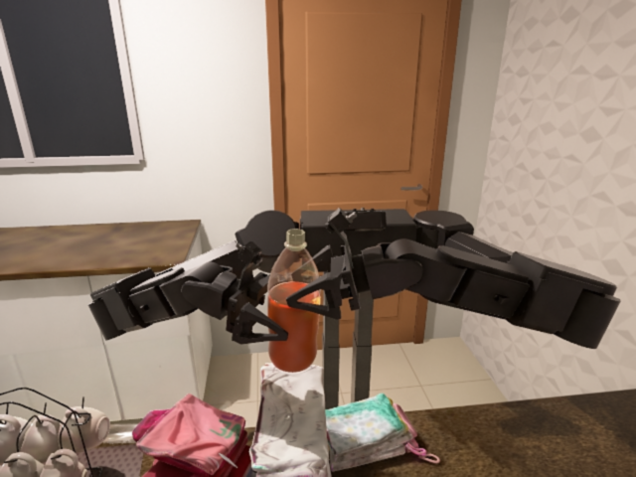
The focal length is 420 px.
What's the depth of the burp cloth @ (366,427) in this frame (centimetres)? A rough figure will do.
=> Approx. 84 cm.
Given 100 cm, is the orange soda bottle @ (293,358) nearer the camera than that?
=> Yes.
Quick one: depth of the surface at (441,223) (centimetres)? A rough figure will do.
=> Approx. 95 cm.
